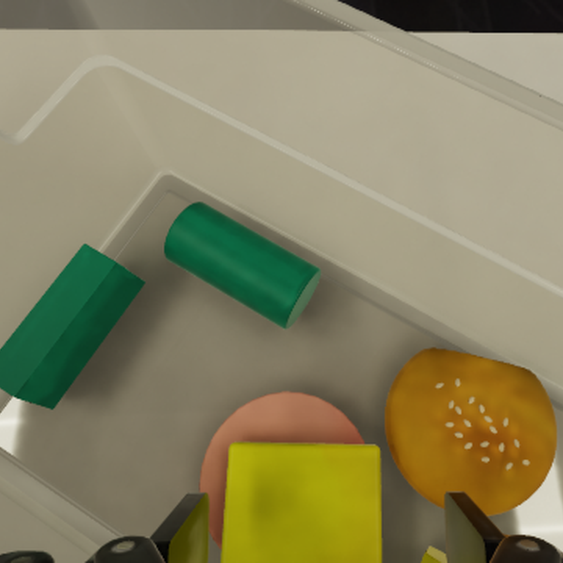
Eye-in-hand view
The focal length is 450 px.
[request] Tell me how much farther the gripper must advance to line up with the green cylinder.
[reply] Estimated 20 millimetres.
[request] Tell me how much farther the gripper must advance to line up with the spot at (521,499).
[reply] Estimated 23 millimetres.
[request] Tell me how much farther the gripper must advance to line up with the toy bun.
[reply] Estimated 19 millimetres.
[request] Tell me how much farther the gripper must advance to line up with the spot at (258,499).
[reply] Estimated 14 millimetres.
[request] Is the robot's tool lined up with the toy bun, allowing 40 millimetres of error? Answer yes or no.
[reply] no
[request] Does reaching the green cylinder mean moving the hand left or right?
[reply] Left!
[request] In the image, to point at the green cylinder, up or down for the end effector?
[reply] That's a move up.
